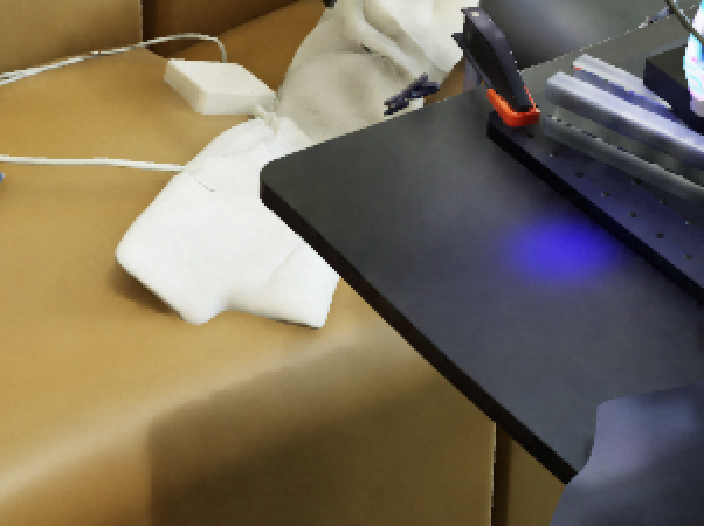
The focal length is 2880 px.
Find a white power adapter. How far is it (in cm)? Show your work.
Position in the image: (239, 82)
Edge pixels: (173, 87), (268, 87)
Size in the image = 268 - 173 = 95 px
Real size: about 8.2 cm
Distance = focal length * real size / size in the image = 2880 * 8.2 / 95 = 248.6 cm
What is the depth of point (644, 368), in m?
1.731
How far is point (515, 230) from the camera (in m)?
1.848
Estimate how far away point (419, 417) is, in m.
2.227
